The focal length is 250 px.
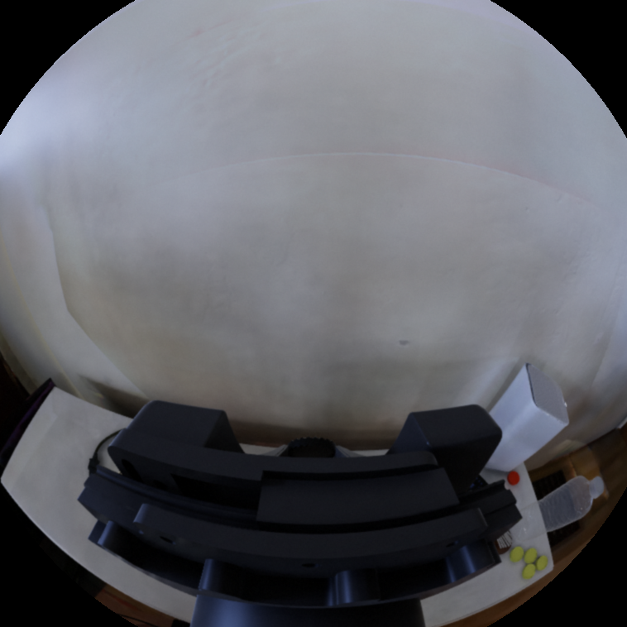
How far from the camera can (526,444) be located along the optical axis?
25.5cm

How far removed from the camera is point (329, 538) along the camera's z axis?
2.1 cm

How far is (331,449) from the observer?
13.4 cm

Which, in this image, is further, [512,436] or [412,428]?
[512,436]

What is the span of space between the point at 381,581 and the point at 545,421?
0.396 metres

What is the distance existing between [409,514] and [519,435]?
1.363 ft

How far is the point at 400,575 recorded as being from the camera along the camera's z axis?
22mm

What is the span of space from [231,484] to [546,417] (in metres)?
0.409

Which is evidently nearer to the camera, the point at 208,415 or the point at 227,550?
the point at 227,550

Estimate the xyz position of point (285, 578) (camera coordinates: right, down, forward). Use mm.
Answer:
(-4, 42, 23)

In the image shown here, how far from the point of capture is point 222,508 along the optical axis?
0.029m

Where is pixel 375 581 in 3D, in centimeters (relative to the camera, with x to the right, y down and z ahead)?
(0.9, 3.8, 1.9)

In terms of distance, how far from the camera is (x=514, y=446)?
27.0 cm

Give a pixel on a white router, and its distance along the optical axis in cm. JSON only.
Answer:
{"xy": [538, 397], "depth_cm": 23.7}

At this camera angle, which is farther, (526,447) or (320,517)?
(526,447)

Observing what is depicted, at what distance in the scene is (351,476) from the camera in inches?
1.24

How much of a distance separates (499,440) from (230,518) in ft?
0.175

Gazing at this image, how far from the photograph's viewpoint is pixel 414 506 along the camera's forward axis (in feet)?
0.083
